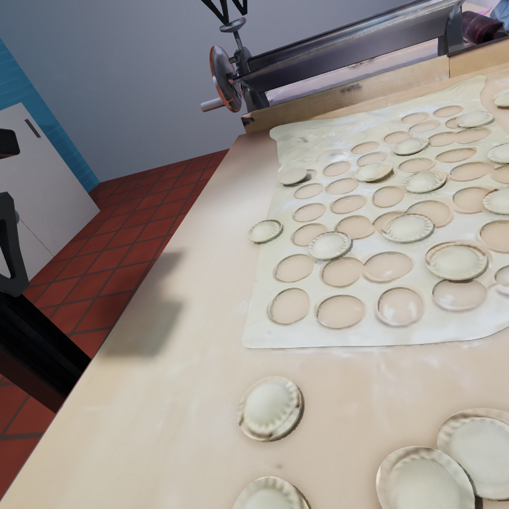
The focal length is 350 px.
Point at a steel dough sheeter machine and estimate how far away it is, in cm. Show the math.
Pixel: (351, 43)
Edges: (231, 84), (461, 16)
Size in the image = sqrt((461 - 231)^2 + (84 - 16)^2) = 240 px
Real size ≈ 50.3 cm
Distance from the camera = focal length * real size / size in the image = 350 * 50.3 / 240 = 73.4 cm
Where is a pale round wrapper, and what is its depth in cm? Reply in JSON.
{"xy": [472, 264], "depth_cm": 29.7}
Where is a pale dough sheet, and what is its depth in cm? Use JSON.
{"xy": [341, 135], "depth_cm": 62.8}
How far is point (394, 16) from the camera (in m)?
0.761
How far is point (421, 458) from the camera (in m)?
0.196
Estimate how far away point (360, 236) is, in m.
0.384
